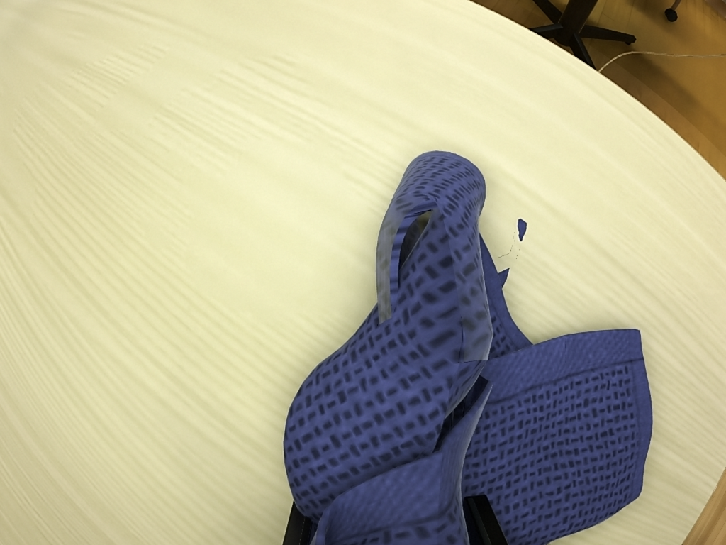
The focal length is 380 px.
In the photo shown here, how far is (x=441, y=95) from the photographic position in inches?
6.25

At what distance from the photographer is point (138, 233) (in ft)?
0.509

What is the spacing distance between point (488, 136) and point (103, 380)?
211 millimetres

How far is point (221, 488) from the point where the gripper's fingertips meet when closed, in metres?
0.076

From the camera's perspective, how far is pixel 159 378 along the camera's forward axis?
143 mm

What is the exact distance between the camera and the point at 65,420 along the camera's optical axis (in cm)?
14.1

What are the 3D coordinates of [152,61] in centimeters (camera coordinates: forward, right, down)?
(17.4, -12.4, -12.5)

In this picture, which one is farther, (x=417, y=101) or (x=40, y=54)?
(x=40, y=54)

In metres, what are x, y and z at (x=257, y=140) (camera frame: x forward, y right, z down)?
(0.159, -0.048, -0.060)

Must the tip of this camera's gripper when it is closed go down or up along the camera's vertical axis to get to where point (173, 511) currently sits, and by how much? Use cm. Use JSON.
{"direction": "down", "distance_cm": 3.0}

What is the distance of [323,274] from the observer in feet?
0.483

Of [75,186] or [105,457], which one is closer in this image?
[105,457]

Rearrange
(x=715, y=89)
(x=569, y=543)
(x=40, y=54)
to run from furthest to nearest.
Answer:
(x=715, y=89) → (x=40, y=54) → (x=569, y=543)

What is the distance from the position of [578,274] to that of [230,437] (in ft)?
0.526

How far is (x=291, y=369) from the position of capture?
0.465ft

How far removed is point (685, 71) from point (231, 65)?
1.710m

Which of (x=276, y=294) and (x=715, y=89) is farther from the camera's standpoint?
(x=715, y=89)

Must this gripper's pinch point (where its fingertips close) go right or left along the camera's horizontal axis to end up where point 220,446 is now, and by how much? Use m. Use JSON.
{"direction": "left", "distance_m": 0.068}

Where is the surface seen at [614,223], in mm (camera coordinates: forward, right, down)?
(145, 115, -22)

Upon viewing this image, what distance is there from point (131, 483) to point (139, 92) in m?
0.206

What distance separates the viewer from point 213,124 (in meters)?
0.162

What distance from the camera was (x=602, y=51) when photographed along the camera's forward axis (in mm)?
961

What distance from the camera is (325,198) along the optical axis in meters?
0.153

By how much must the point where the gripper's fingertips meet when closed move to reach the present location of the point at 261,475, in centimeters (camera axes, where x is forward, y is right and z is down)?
(3.1, -5.0, 0.4)

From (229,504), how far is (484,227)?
0.160 m

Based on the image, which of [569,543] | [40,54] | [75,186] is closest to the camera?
[569,543]

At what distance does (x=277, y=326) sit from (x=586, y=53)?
122.3 centimetres
